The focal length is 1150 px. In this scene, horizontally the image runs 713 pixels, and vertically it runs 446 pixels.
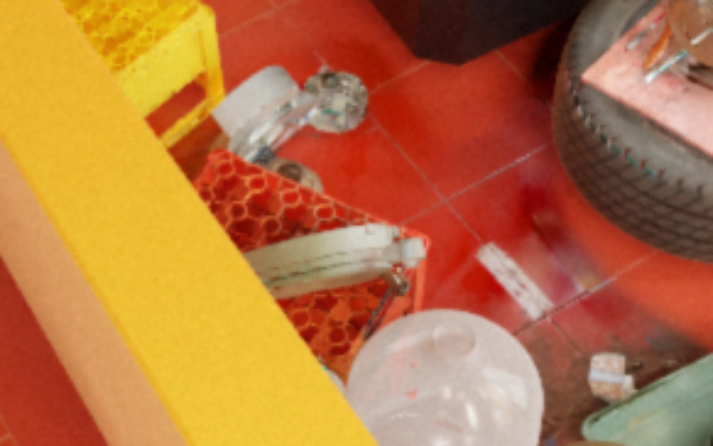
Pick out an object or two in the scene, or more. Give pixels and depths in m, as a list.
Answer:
- curved metal shell (376, 258): 1.706 m

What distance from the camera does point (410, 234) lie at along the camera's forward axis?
6.062 feet

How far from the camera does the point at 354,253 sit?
1689 millimetres

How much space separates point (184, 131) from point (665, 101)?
892 millimetres

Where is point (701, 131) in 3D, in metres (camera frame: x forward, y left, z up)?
(2.009, -0.564, 0.149)

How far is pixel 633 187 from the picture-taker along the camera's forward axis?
2028 mm

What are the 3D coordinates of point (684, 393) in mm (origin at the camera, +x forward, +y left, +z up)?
(1946, -529, -279)

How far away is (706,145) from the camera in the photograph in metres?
1.991

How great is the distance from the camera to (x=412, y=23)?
90.82 inches

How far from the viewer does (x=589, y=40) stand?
2140mm

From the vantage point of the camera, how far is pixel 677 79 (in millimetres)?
2073

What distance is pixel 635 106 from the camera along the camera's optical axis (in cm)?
203.9
